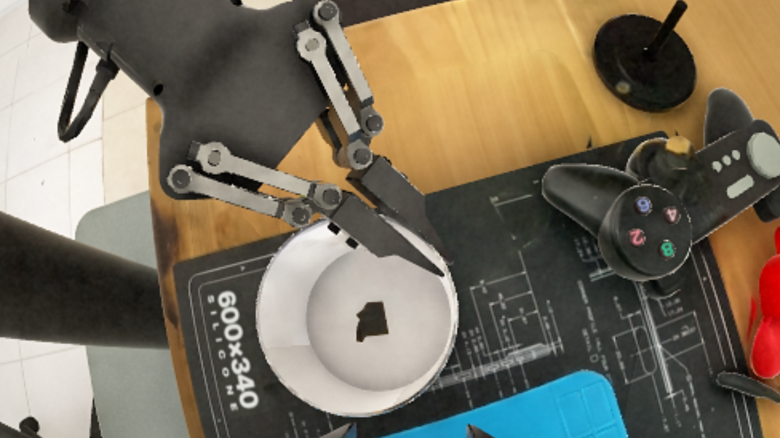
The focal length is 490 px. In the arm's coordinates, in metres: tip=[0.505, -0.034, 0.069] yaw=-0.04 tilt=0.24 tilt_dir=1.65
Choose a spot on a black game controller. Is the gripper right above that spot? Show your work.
Black game controller: pixel (736, 175)
Going straight down, the gripper lands at: (421, 401)
Error right in the picture: about 0.187 m
Error up in the picture: about 0.121 m
Picture right, in the arm's axes = (cos(yaw), sin(yaw)) = (cos(-0.04), sin(-0.04)) = (0.999, -0.040)
Picture up, in the arm's axes = (-sin(yaw), cos(yaw)) = (0.040, 0.999)
Move = error right * picture right + error up * picture up = 0.187 * (0.999, -0.040) + 0.121 * (0.040, 0.999) = (0.192, 0.113) m
Goal = tip + move = (0.505, -0.034) + (0.192, 0.113) = (0.697, 0.079) m
Distance to move = sqrt(0.192^2 + 0.113^2) = 0.223 m
Lined up (within 0.02 m)? 0.223 >= 0.02, so no
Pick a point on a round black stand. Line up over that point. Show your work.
Round black stand: pixel (662, 59)
Going straight down, the gripper lands at: (421, 401)
Error right in the picture: about 0.169 m
Error up in the picture: about 0.218 m
Picture right, in the arm's axes = (cos(yaw), sin(yaw)) = (cos(-0.04), sin(-0.04)) = (0.999, -0.040)
Picture up, in the arm's axes = (-sin(yaw), cos(yaw)) = (0.040, 0.999)
Move = error right * picture right + error up * picture up = 0.169 * (0.999, -0.040) + 0.218 * (0.040, 0.999) = (0.178, 0.211) m
Goal = tip + move = (0.505, -0.034) + (0.178, 0.211) = (0.683, 0.177) m
Distance to move = sqrt(0.178^2 + 0.211^2) = 0.276 m
Lined up to begin with (within 0.02 m)? 0.276 >= 0.02, so no
